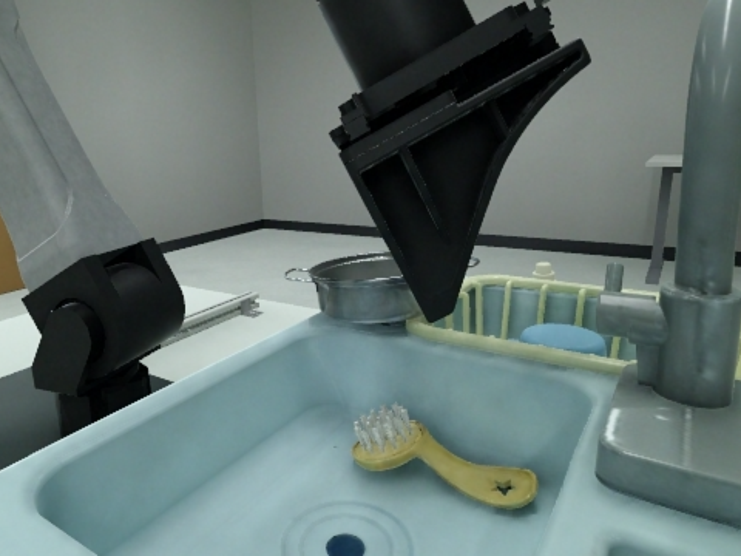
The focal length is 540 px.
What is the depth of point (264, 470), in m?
0.302
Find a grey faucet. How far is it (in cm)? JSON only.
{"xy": [675, 406], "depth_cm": 20.5}
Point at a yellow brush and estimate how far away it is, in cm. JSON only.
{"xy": [394, 450], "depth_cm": 28.8}
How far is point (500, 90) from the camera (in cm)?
20.8
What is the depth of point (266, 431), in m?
0.319
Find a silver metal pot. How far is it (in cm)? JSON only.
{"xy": [378, 301], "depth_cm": 32.9}
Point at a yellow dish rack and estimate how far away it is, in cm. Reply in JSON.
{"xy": [601, 363], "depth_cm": 26.8}
